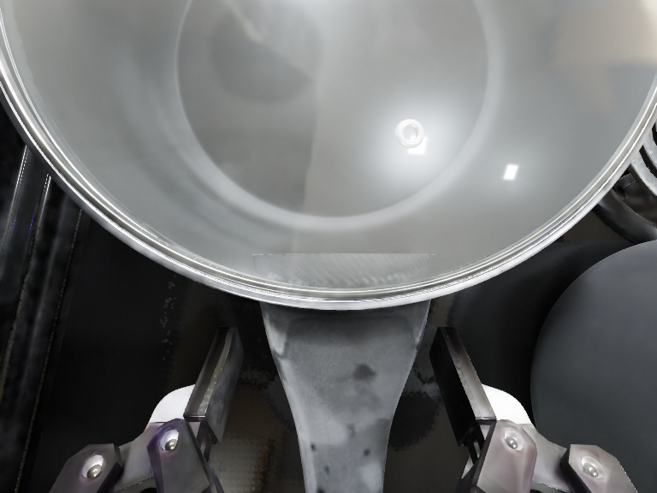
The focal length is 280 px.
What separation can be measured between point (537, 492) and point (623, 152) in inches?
4.60

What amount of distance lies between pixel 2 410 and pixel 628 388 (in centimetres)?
32.2

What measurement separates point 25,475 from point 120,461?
0.172 metres

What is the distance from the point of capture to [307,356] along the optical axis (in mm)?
100

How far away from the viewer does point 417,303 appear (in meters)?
0.103

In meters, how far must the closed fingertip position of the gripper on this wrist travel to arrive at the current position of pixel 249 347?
0.074

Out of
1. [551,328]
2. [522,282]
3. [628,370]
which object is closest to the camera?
[628,370]

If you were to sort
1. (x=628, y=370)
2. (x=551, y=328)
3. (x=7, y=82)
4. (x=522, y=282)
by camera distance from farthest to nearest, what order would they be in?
(x=522, y=282) → (x=551, y=328) → (x=628, y=370) → (x=7, y=82)

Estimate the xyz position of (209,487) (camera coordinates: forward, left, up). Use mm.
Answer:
(71, 30, -61)

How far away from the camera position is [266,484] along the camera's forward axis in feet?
0.569

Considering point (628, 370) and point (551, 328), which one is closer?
point (628, 370)

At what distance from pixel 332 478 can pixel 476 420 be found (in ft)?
0.172

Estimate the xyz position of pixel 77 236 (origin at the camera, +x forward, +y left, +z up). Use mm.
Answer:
(171, 154, 6)

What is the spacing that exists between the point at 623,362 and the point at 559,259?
0.079 m

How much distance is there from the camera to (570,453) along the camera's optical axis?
0.255ft

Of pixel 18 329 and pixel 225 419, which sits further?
pixel 18 329

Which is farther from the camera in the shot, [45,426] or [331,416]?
[45,426]

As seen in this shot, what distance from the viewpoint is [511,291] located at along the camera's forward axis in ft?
0.590

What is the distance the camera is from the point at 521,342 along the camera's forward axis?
0.179m

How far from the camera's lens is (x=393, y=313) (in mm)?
101

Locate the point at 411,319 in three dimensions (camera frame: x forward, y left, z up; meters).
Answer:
(0.103, -0.031, -0.027)

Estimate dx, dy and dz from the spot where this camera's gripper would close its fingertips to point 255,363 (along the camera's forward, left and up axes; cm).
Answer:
(4.1, 5.0, -4.0)

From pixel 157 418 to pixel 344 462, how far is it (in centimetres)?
6.4

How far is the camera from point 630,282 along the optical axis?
13.6cm

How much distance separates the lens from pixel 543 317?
7.08 inches

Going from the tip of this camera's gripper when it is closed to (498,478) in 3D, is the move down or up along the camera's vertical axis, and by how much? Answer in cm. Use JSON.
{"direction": "down", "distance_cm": 2.7}

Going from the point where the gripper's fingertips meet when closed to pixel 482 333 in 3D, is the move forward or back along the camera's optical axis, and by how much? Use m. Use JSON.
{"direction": "forward", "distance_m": 0.044}
